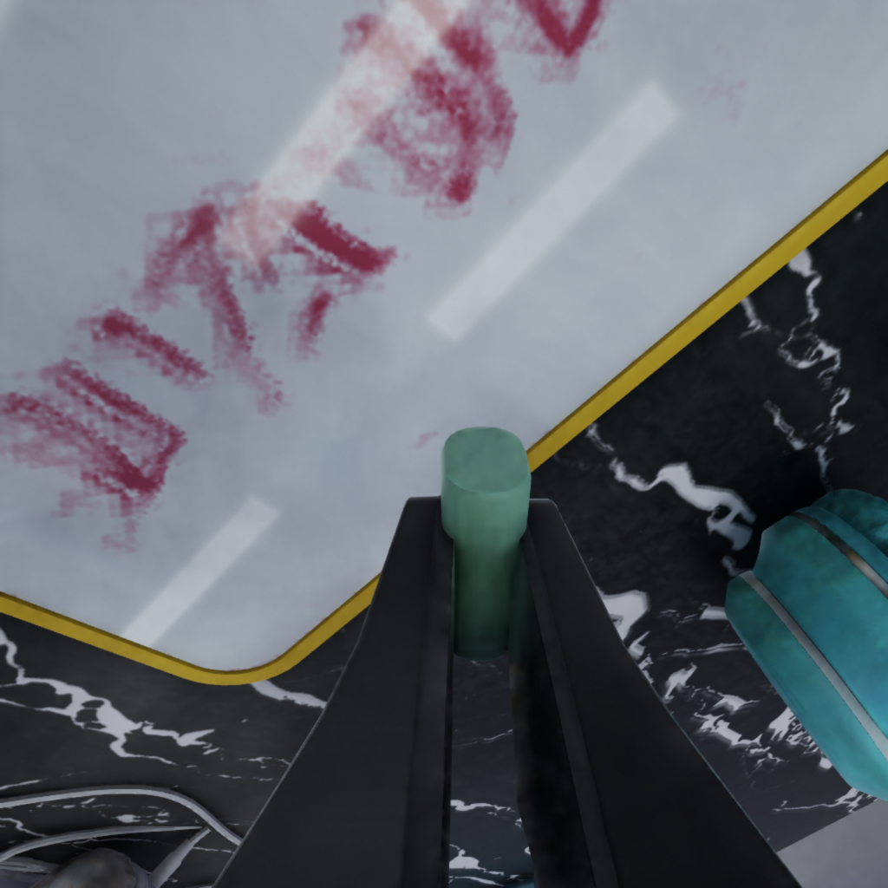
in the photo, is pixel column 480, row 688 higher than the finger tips no
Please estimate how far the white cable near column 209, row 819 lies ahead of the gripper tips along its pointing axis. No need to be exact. approx. 0.07 meters
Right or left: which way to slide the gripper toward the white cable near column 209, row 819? left
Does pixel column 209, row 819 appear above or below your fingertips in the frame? below
